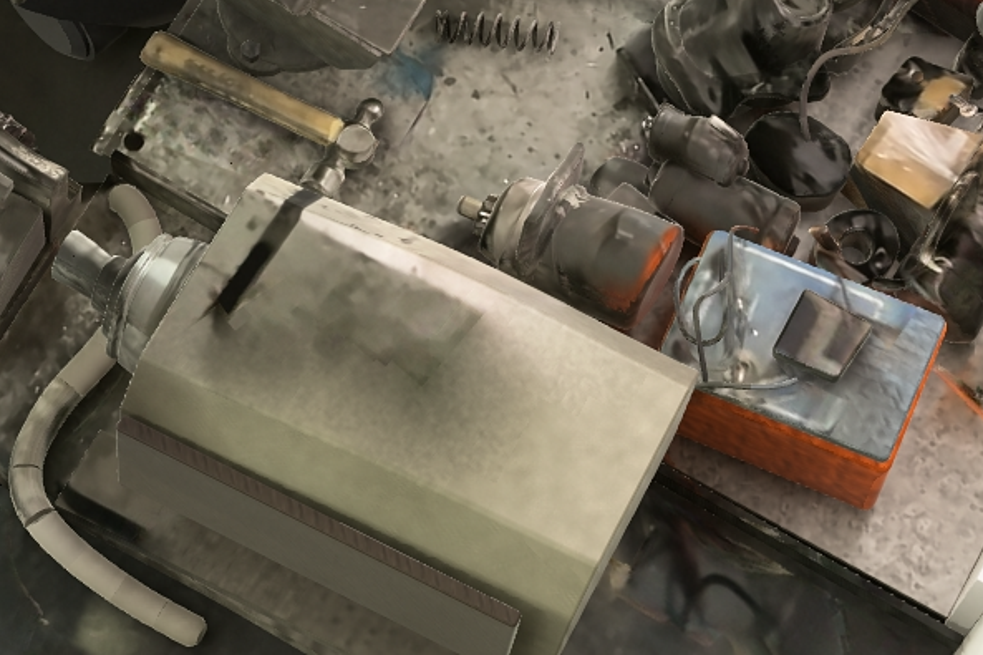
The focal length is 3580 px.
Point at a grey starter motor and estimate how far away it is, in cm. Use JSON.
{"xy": [577, 266], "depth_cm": 261.4}
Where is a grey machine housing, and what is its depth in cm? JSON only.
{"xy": [458, 415], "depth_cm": 235.8}
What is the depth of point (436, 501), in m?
2.34
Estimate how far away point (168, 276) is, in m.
2.46
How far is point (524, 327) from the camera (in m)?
2.39
